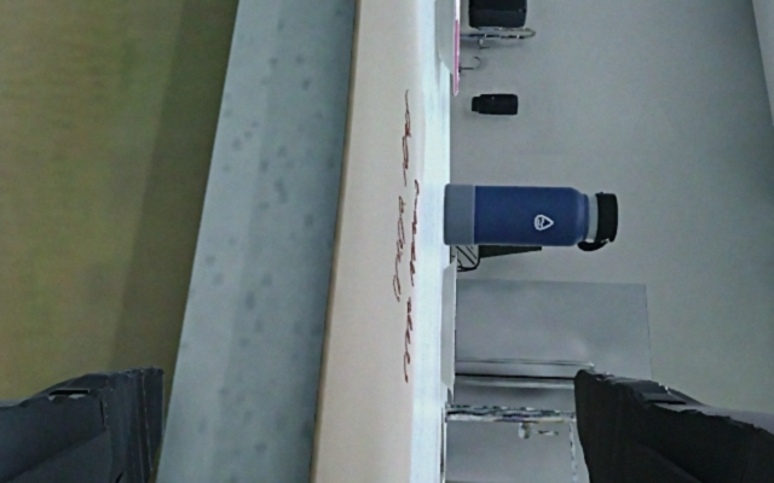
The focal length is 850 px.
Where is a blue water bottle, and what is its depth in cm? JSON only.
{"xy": [472, 203], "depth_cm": 119.5}
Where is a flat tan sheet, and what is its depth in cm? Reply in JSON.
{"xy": [380, 222], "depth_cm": 20.4}
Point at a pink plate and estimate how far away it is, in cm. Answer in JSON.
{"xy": [446, 15], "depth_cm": 69.3}
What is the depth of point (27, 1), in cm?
25.2
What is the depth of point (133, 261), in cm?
21.1
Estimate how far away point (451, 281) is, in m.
1.191
